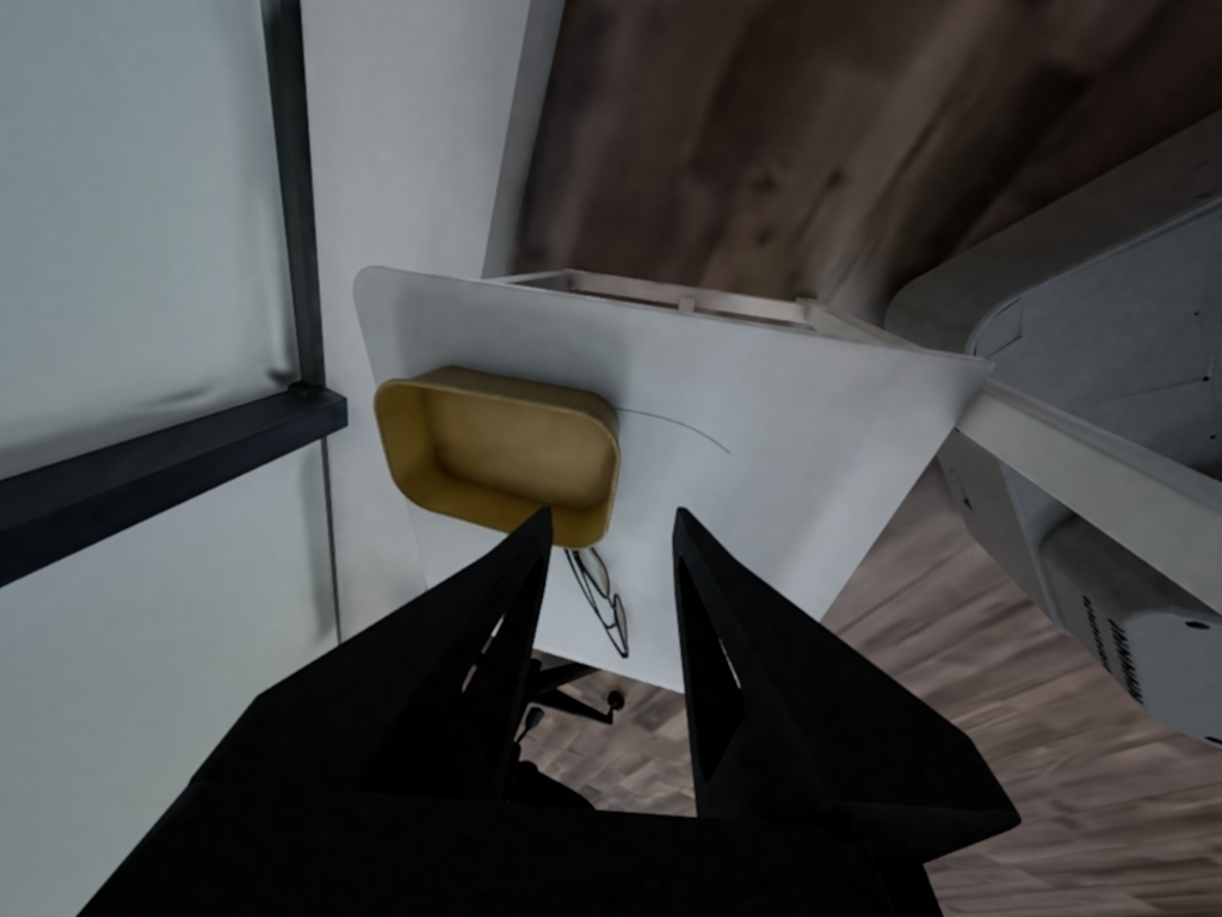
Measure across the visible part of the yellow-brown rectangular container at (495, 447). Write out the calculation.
True size ≈ 17.3 cm
Edges: (378, 432), (618, 477)
Size in the image = sqrt((618 - 378)^2 + (477 - 432)^2) = 244 px
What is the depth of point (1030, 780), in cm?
96.7
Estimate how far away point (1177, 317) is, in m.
0.297
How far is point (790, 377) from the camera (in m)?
0.211
